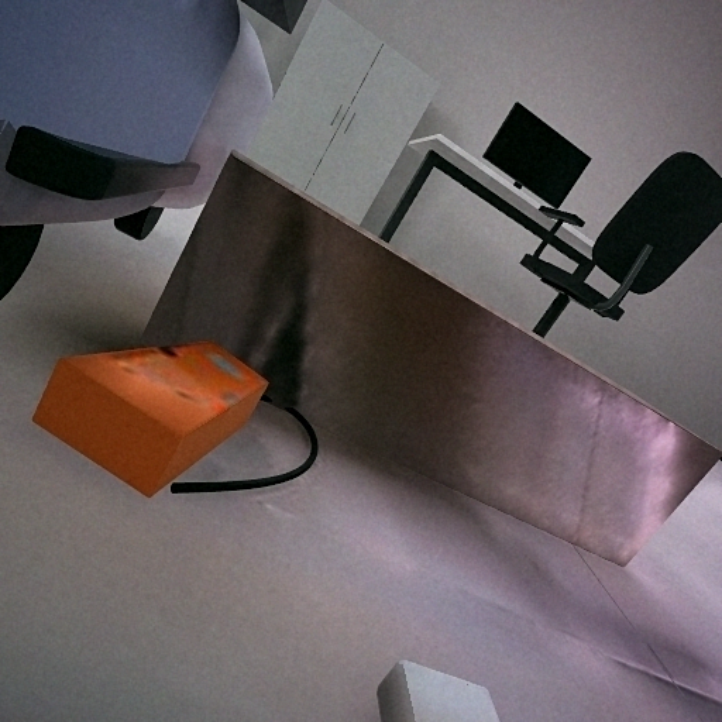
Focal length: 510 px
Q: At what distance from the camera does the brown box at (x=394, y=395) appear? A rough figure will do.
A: 59 cm
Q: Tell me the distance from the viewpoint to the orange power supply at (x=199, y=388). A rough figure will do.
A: 40 cm
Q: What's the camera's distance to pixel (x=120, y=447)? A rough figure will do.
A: 34 cm
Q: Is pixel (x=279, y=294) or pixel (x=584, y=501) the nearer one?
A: Pixel (x=279, y=294)
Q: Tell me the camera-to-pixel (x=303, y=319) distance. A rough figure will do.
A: 55 cm
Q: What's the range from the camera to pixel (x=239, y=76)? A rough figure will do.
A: 58 cm
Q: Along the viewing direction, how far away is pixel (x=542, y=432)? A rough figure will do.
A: 64 cm
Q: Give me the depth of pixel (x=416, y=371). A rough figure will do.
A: 58 cm
